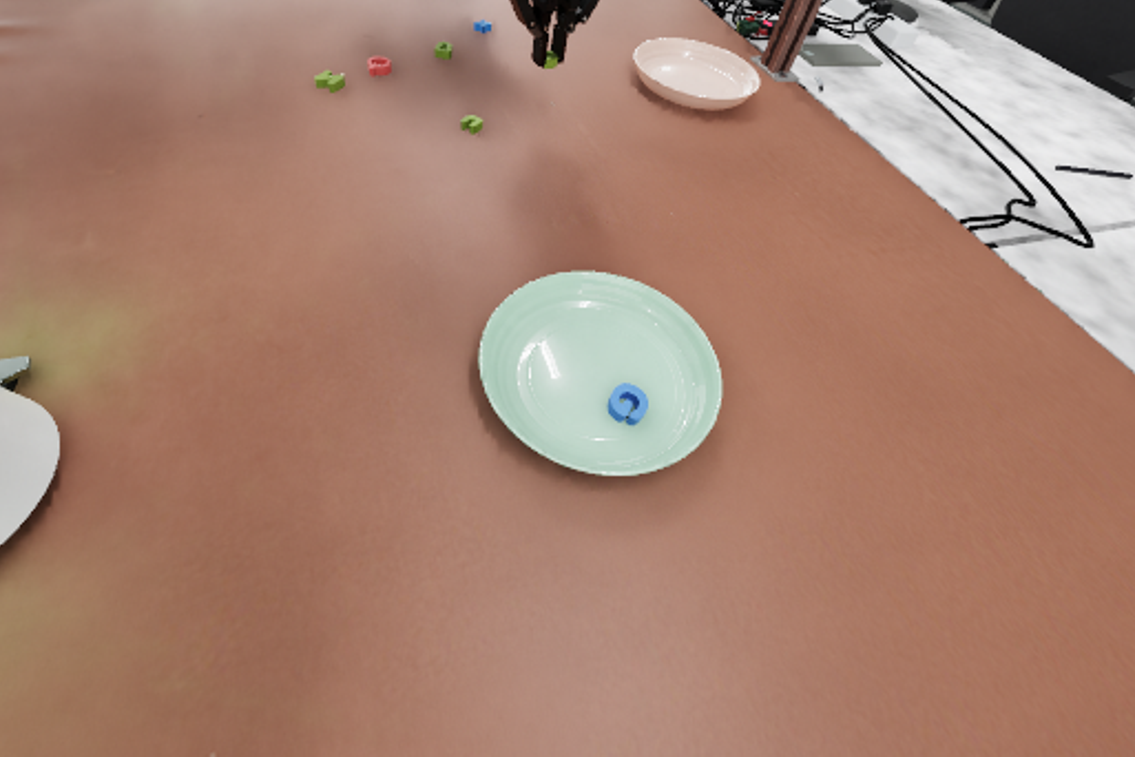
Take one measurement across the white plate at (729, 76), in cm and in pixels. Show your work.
Real span ≈ 19.6 cm
Opposite edges: (635, 62), (758, 87)
Span in the image = √((758 − 635)² + (87 − 62)²) = 126 px
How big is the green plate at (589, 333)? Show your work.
Real span ≈ 19.9 cm
Opposite edges: (480, 374), (720, 374)
Span in the image = 720 − 480 = 240 px
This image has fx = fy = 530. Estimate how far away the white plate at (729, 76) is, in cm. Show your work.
Depth = focal length × real span / span in the image = 530 × 19.6 / 126 = 82.4 cm
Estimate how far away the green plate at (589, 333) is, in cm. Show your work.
Depth = focal length × real span / span in the image = 530 × 19.9 / 240 = 43.9 cm
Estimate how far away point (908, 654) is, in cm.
34.6
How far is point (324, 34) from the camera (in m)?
0.805
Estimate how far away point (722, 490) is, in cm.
40.4
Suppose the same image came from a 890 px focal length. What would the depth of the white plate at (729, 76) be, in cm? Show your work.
Depth = focal length × real span / span in the image = 890 × 19.6 / 126 = 138.4 cm
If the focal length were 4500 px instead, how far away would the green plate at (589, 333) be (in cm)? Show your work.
Depth = focal length × real span / span in the image = 4500 × 19.9 / 240 = 373.1 cm
